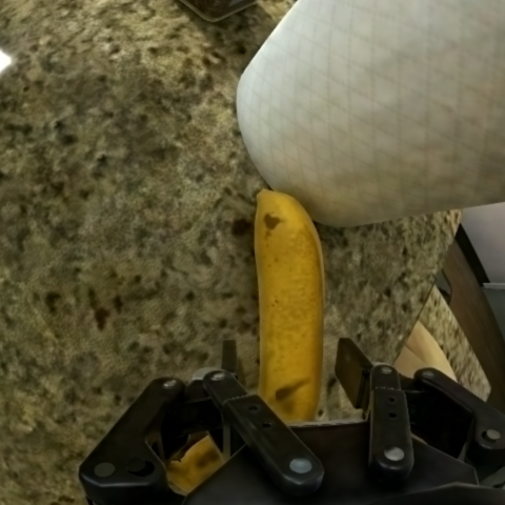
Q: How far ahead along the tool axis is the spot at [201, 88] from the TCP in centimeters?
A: To be level with the spot at [201, 88], the gripper must still advance 3.8 centimetres.
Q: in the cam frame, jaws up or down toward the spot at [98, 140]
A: The gripper, to aim squarely at the spot at [98, 140], must move in the image up.
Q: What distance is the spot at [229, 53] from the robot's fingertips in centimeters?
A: Right now, the spot at [229, 53] is 18.9 centimetres from the gripper tips.
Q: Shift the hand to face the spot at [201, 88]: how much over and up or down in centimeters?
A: Before approaching the spot at [201, 88], the arm must first move 4.6 centimetres to the left and 14.8 centimetres up.
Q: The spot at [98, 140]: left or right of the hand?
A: To bring the tool in line with the spot at [98, 140], nudge it left.
